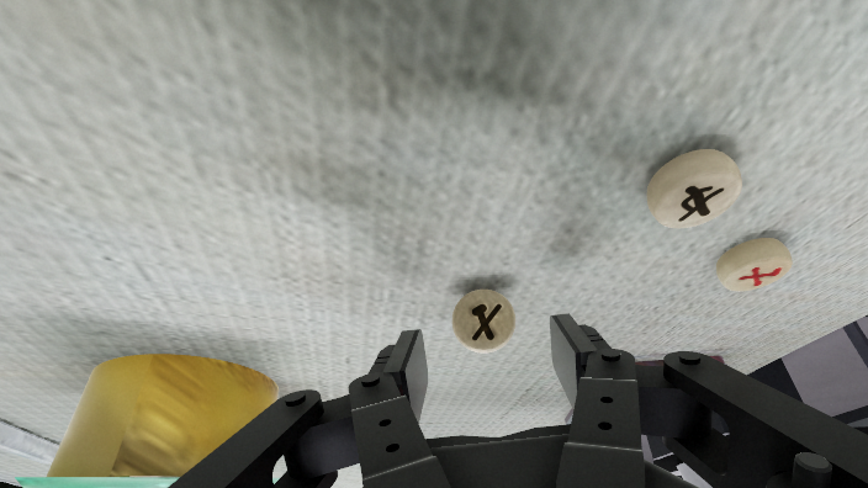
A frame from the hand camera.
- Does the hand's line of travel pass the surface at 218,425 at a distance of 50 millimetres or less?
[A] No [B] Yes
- [A] No
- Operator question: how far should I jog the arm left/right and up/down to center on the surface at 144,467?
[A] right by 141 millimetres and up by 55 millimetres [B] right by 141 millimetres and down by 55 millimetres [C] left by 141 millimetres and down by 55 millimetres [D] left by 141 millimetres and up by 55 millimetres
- [C] left by 141 millimetres and down by 55 millimetres
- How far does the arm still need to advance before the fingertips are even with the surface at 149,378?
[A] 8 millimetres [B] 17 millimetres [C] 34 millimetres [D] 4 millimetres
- [C] 34 millimetres
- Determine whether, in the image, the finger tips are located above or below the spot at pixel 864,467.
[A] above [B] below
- [A] above
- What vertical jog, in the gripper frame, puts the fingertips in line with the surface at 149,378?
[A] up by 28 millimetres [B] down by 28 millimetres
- [B] down by 28 millimetres
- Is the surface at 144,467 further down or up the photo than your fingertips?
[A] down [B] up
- [A] down
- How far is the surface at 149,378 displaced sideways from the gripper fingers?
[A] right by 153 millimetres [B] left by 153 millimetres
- [B] left by 153 millimetres
